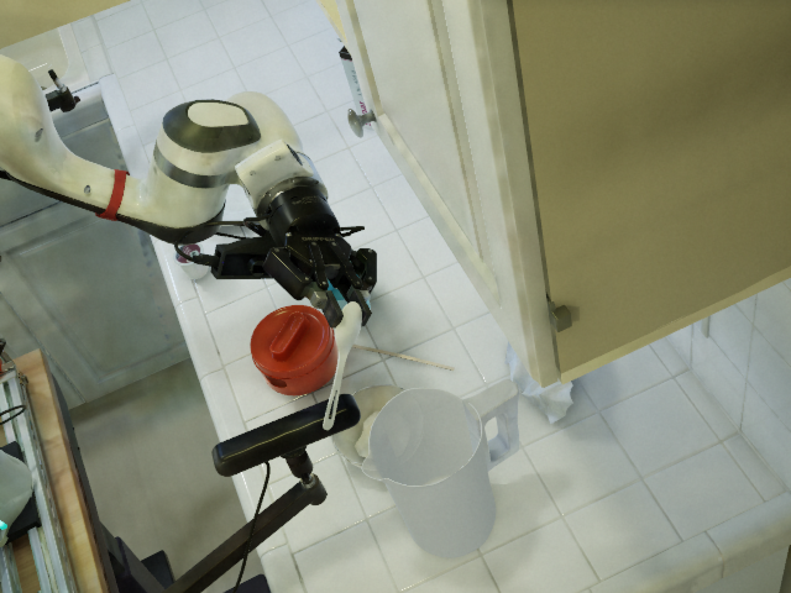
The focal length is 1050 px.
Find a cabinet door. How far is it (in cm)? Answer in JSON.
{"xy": [445, 146], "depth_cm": 78.4}
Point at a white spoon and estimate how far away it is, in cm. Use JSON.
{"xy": [346, 336], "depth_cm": 111.2}
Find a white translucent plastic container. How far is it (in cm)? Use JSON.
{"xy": [415, 467], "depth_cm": 132.6}
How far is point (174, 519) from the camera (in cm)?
249.7
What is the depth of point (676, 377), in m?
1.39
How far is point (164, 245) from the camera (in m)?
1.74
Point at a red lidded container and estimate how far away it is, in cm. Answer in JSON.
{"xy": [297, 357], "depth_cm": 146.7}
